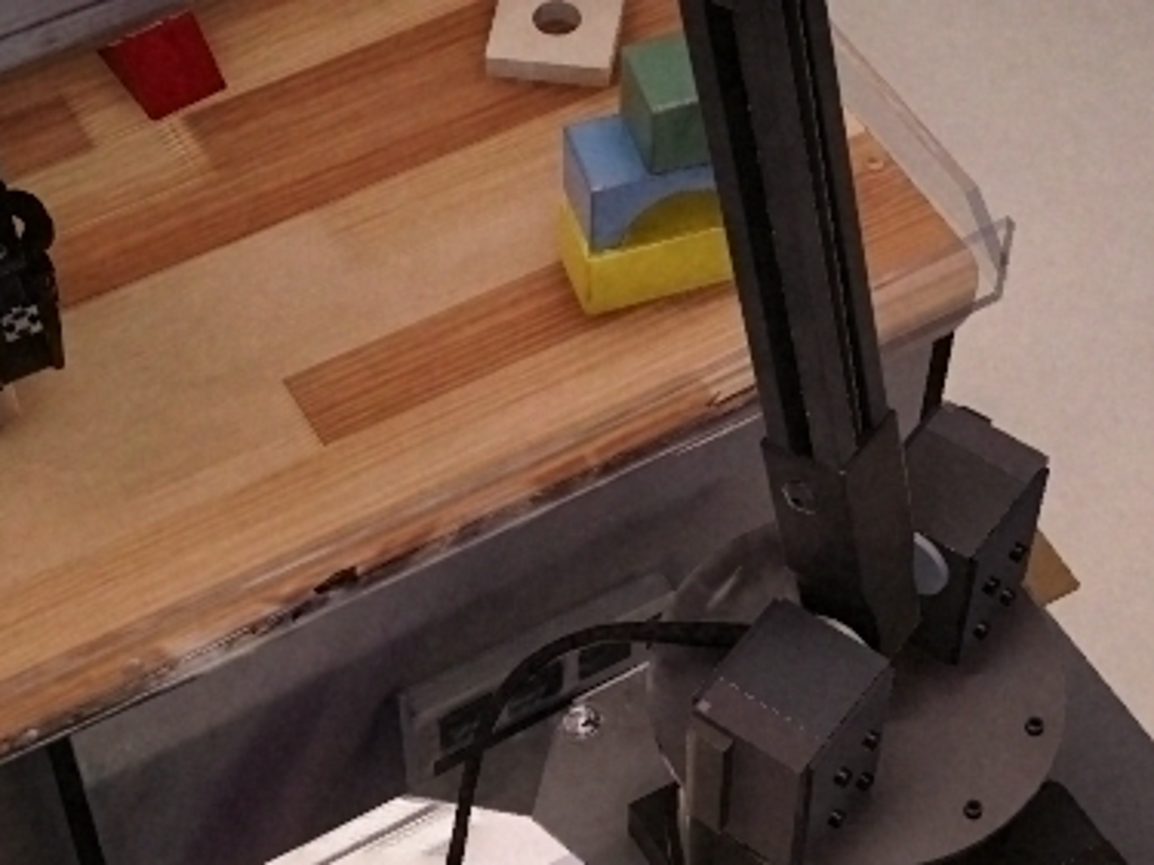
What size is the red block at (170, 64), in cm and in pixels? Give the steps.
Physical span ≈ 3.1 cm
Endpoints: (125, 86), (208, 47)
Apparent span = √((208 - 125)² + (86 - 47)²) = 92 px
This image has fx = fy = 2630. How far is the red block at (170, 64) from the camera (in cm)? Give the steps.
Distance = focal length · physical span / apparent span = 2630 · 3.1 / 92 = 88.6 cm
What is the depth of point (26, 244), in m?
0.720
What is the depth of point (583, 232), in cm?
83.0
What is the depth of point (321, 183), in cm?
88.2
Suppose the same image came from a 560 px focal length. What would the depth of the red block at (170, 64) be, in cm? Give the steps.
Distance = focal length · physical span / apparent span = 560 · 3.1 / 92 = 18.9 cm
